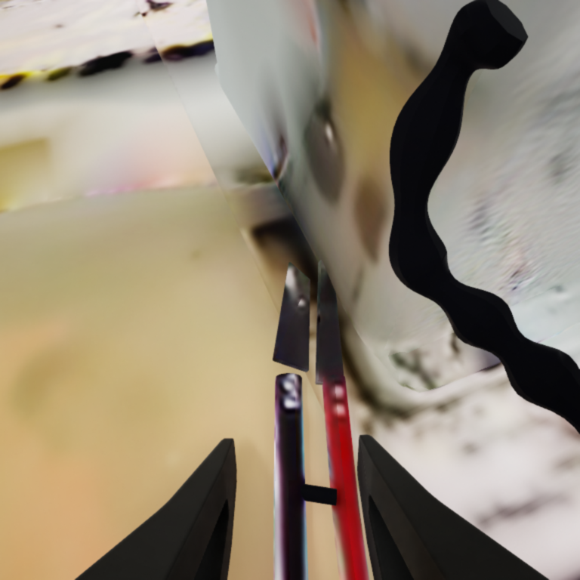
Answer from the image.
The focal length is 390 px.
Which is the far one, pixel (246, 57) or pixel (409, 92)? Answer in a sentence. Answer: Pixel (246, 57) is further.
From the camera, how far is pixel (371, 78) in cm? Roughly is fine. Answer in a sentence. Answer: I'd say 8 cm.
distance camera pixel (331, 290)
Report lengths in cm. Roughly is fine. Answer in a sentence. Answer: That's 14 cm.
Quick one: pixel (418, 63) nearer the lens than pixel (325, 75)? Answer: yes
